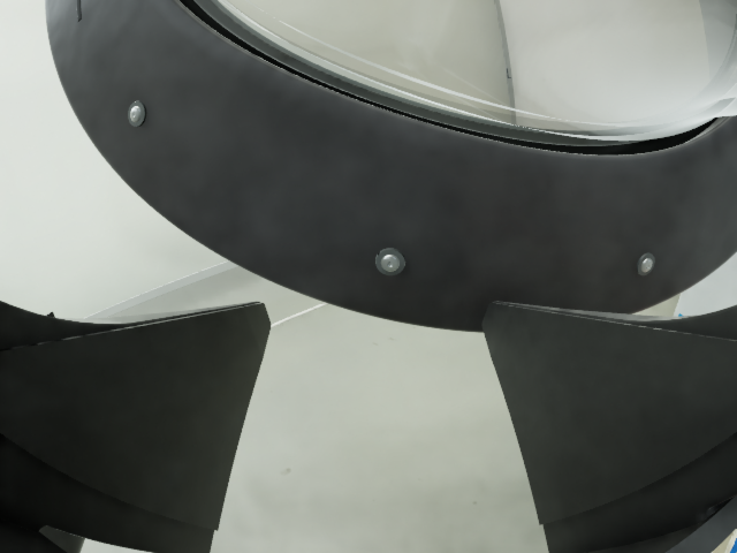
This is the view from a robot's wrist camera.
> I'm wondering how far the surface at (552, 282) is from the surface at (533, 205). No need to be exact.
3cm
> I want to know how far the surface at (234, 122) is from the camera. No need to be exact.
9cm
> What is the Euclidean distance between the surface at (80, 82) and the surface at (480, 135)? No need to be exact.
17cm
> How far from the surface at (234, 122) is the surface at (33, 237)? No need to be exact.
84cm
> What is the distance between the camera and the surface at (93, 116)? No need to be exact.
9cm
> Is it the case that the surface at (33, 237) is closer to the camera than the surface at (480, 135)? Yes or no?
No
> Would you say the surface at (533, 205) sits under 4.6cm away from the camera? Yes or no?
No
